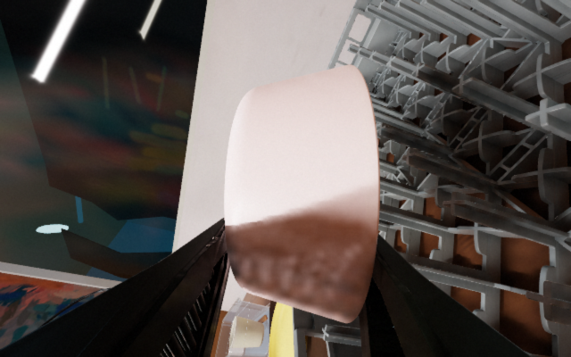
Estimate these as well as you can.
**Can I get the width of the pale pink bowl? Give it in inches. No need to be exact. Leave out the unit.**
2

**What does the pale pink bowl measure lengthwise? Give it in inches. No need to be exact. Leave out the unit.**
3

